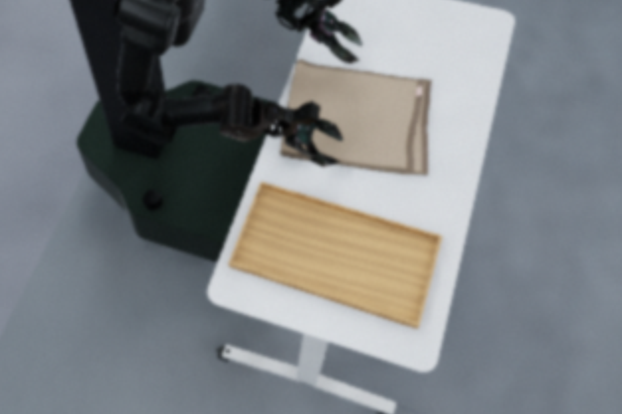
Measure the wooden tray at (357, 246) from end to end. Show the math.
Actual size ~ 48.7 cm
Endpoints: (247, 223), (427, 281)
Apparent size = sqrt((427 - 247)**2 + (281 - 223)**2) = 189 px
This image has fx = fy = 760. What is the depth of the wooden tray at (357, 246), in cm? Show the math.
Distance from the camera = focal length * actual size / apparent size = 760 * 48.7 / 189 = 195.8 cm
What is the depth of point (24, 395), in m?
2.661
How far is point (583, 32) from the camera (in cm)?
329.9
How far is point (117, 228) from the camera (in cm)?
295.7
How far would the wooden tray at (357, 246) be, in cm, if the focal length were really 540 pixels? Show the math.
Distance from the camera = focal length * actual size / apparent size = 540 * 48.7 / 189 = 139.1 cm
